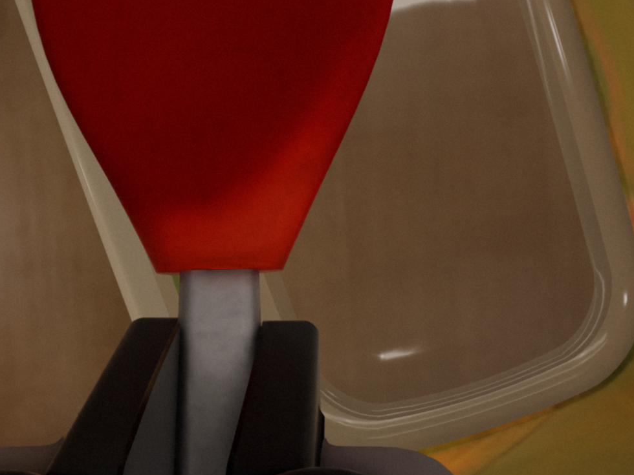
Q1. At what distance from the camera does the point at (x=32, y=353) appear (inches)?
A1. 8.5 inches

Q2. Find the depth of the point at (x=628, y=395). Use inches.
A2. 7.3 inches

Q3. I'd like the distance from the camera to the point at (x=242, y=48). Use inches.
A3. 3.8 inches

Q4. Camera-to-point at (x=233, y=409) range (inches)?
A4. 3.5 inches

